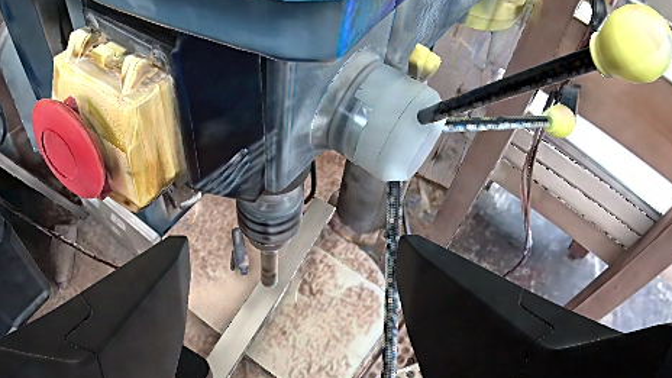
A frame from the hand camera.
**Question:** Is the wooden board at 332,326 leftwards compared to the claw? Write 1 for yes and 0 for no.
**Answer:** 0

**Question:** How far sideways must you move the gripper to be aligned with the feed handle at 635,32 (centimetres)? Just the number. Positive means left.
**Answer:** -10.3

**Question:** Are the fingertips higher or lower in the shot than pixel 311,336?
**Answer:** higher

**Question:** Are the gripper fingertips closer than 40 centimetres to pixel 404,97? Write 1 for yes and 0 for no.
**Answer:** 1

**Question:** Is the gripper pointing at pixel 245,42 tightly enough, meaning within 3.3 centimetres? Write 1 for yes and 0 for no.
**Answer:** 0

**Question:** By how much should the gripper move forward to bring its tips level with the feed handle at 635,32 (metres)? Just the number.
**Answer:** 0.030

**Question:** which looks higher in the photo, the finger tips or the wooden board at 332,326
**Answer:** the finger tips

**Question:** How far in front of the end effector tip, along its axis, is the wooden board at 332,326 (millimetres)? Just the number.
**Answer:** 323

